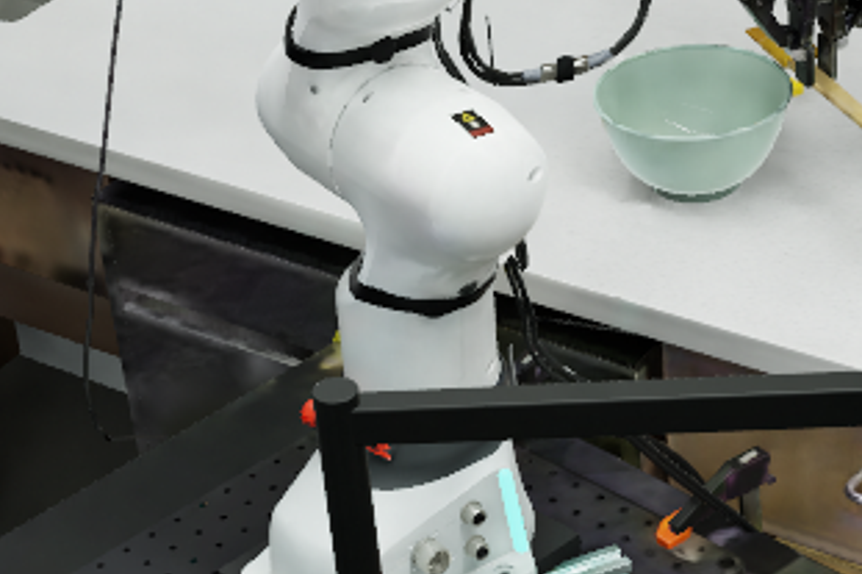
What's the z-distance of the green bowl from the camera?
A: 32 feet
B: 8 feet
C: 64 feet
D: 16 feet
=> B
Tell me if the green bowl is wider than 1 foot.
A: Yes
B: No
=> B
